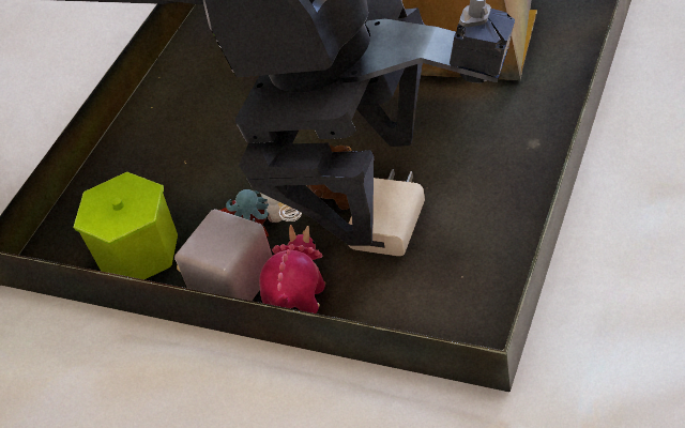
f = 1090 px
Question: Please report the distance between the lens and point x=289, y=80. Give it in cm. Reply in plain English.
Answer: Depth: 55.5 centimeters.

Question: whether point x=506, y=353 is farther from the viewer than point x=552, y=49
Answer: No.

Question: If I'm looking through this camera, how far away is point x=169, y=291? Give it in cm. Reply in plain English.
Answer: Looks like 60.9 centimeters.

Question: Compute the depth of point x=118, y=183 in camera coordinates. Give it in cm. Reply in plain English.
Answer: Estimated at 65.5 centimeters.

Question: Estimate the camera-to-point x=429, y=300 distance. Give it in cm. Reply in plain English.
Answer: Around 61.0 centimeters.

